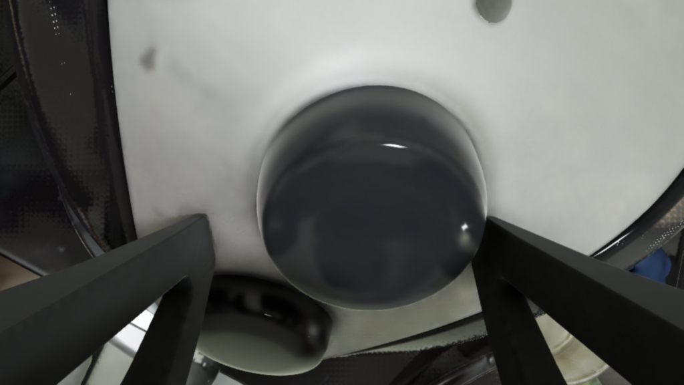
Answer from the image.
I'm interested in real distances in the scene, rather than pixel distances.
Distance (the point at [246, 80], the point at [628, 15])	8.2cm.
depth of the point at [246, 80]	7.2cm.
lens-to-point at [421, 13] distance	7.1cm.
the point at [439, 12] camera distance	7.1cm.
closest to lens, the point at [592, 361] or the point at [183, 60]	The point at [183, 60].
